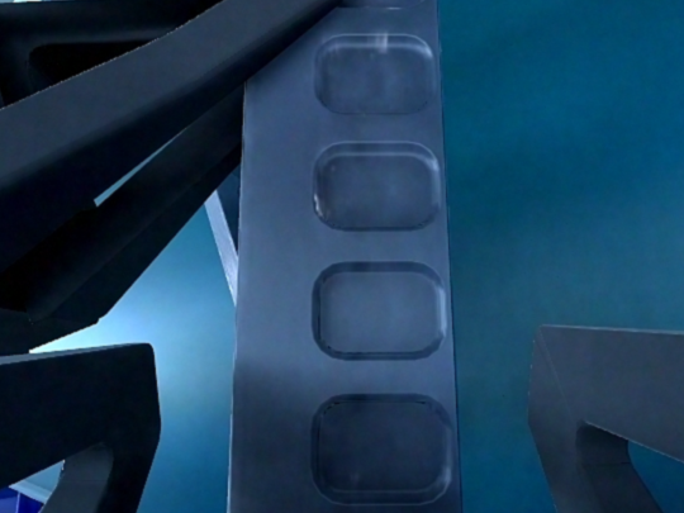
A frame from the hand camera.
Prompt: Measure how far the surface at 137,214 and the surface at 52,114 are from each other. Measure in millimetres.
Response: 28 millimeters

Prompt: How far is the surface at 509,160 from me, looking through this camera (millimetres)?
Response: 169 millimeters

Prompt: Between the surface at 509,160 and the surface at 597,233, what's the distance (millimetres)?
Response: 37 millimeters

Prompt: The surface at 469,274 — depth (millimetres)?
Response: 173 millimeters

Prompt: How far is the surface at 469,274 from the surface at 525,270 (millimetres)?
Response: 19 millimeters

Prompt: Relative to the surface at 137,214, how far back does the surface at 597,233 sit (millimetres)?
Response: 49 millimeters

Prompt: How far back from the lens is the surface at 427,231 (millimetres)?
Response: 84 millimeters

